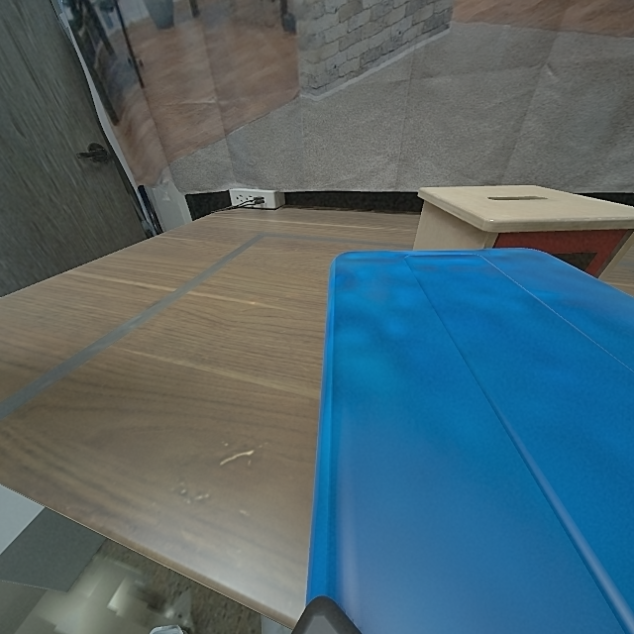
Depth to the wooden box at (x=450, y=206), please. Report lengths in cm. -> 23.8 centimeters.
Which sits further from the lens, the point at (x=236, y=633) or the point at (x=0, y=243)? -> The point at (x=0, y=243).
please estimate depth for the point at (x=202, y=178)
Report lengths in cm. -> 69.4 centimeters.
